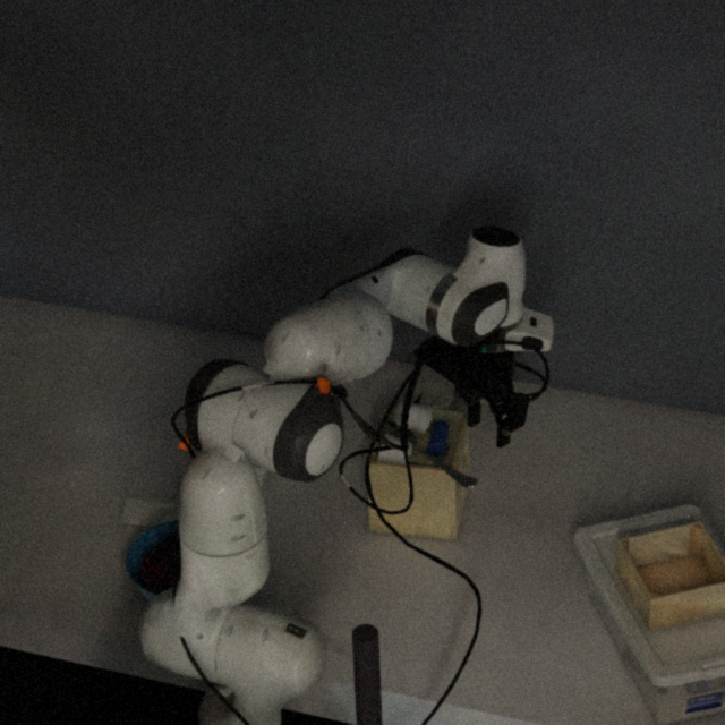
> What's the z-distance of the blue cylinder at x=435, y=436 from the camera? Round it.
Roughly 10ft.
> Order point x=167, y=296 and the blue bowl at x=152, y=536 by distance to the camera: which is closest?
Should be the blue bowl at x=152, y=536.
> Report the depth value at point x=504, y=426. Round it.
Somewhere near 9ft.
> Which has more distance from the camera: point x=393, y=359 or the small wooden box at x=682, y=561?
Looks like point x=393, y=359.
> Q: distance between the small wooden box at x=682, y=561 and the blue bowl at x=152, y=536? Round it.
That's roughly 3ft.
